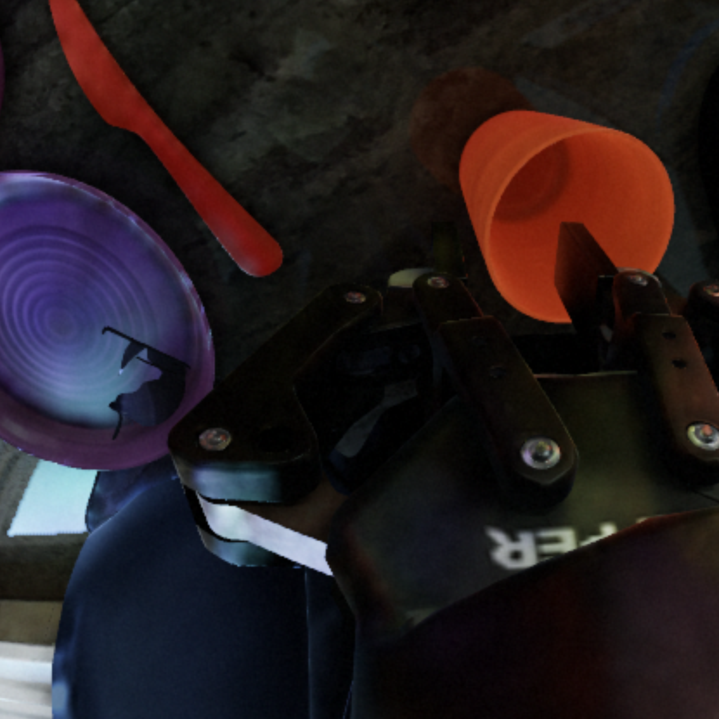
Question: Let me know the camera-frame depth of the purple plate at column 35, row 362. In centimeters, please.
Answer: Depth: 29.9 cm.

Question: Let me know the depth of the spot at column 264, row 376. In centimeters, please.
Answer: Depth: 9.7 cm.

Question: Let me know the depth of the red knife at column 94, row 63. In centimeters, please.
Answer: Depth: 20.7 cm.

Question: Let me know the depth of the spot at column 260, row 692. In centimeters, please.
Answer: Depth: 23.1 cm.

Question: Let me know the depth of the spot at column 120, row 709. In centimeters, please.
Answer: Depth: 23.0 cm.

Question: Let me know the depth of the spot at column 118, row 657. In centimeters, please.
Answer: Depth: 24.9 cm.

